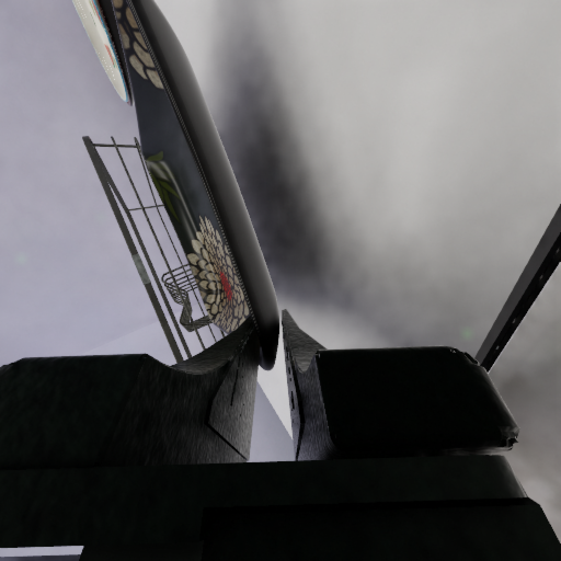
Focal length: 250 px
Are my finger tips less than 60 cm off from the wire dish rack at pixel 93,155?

Yep.

